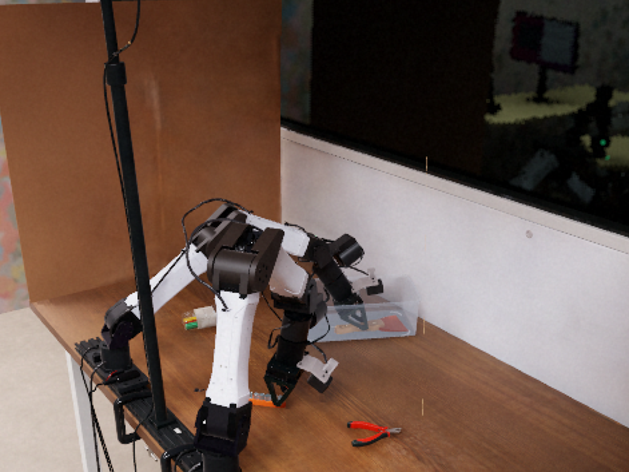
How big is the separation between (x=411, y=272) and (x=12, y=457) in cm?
163.1

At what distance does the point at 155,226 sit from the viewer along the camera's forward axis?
2.323 m

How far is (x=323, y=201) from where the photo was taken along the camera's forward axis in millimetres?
2333

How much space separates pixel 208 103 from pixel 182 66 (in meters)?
0.135

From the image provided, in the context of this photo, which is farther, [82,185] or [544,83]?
[82,185]

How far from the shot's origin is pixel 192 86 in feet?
7.391

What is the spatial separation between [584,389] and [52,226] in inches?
56.13

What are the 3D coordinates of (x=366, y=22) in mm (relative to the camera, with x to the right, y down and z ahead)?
(138, -560, 2090)

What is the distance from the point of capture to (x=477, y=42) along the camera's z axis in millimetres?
1773

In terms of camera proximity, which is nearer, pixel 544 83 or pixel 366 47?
pixel 544 83

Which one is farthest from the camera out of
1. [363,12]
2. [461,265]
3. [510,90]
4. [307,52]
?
[307,52]

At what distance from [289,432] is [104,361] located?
17.66 inches

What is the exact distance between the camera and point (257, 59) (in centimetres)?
233.3

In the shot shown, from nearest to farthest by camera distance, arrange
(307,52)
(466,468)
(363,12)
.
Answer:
(466,468) → (363,12) → (307,52)

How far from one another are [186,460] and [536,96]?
3.361 feet

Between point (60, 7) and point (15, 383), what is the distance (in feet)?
5.937

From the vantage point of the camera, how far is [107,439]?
283.7 cm

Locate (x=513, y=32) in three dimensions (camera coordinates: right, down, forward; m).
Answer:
(0.426, -0.433, 1.681)

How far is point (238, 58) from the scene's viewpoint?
2.301 m

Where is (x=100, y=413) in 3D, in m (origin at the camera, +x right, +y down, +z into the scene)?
(-0.817, 0.681, 3.001)

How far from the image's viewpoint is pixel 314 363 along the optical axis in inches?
62.86

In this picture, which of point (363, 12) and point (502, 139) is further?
point (363, 12)

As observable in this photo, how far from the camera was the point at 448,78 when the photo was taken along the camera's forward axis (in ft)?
6.143
